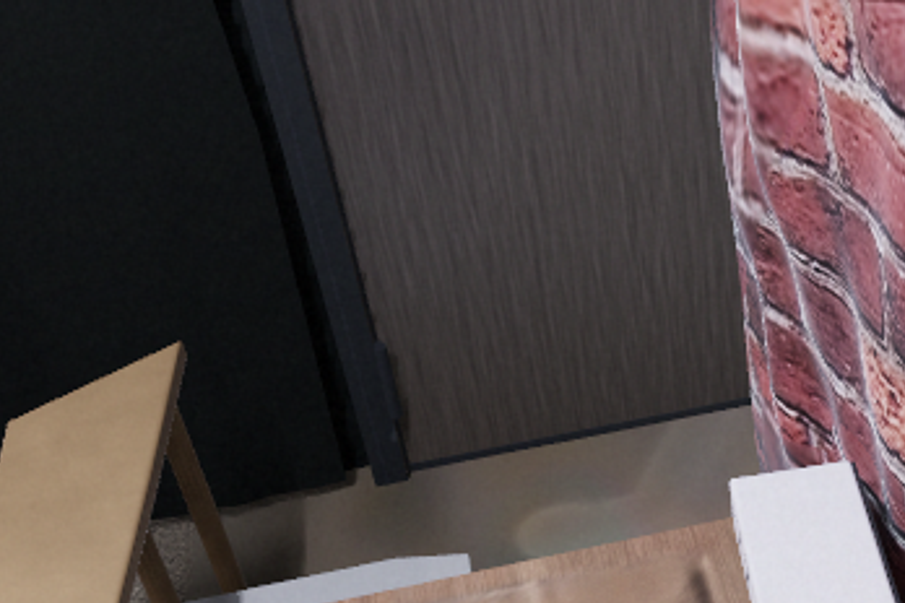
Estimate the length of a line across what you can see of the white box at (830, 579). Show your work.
True size ≈ 7.7 cm
Edge pixels: (751, 597), (889, 566)
Size in pixels = √((889 − 751)² + (597 − 566)²) = 141 px
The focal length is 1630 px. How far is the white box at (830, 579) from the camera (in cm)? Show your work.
Depth = focal length × true size / size in pixels = 1630 × 7.7 / 141 = 89.0 cm
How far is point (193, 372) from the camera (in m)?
2.18
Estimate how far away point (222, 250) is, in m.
2.08
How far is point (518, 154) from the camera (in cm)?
208.5
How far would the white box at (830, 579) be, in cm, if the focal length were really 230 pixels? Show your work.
Depth = focal length × true size / size in pixels = 230 × 7.7 / 141 = 12.6 cm
